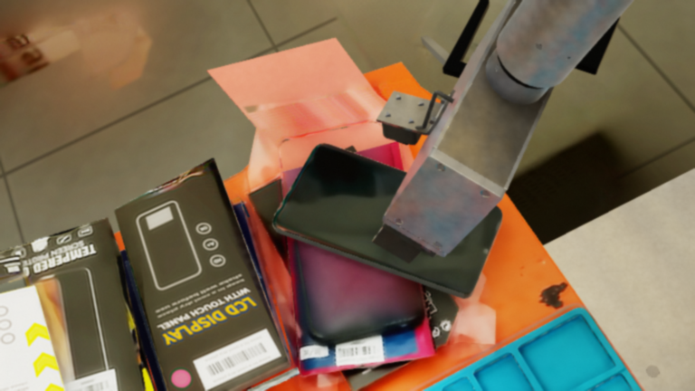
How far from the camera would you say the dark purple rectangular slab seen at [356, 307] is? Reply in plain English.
22.8 in, roughly.
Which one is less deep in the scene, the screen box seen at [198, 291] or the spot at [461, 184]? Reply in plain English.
the spot at [461, 184]
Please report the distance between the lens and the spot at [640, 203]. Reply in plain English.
Approximately 36.2 in.
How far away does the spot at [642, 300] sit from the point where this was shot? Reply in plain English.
Close to 34.1 in.
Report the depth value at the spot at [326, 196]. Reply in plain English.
24.3 in, roughly.
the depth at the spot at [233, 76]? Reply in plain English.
28.0 in, roughly.
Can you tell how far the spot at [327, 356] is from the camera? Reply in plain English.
Approximately 22.2 in.
